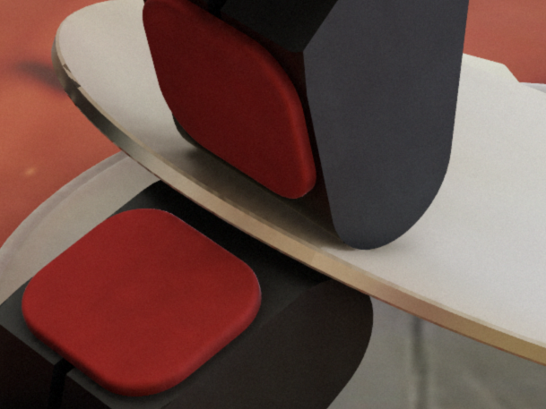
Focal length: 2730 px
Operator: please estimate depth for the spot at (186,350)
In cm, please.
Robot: Estimated at 40.8 centimetres.
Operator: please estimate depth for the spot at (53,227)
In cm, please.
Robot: The depth is 54.3 centimetres.
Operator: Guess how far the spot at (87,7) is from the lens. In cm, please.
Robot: It's about 50.6 centimetres away.
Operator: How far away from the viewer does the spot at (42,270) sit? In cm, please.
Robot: About 42.6 centimetres from the camera.
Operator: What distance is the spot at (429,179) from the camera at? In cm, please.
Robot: Maybe 42.4 centimetres.
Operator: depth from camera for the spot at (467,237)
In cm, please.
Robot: Somewhere near 44.9 centimetres.
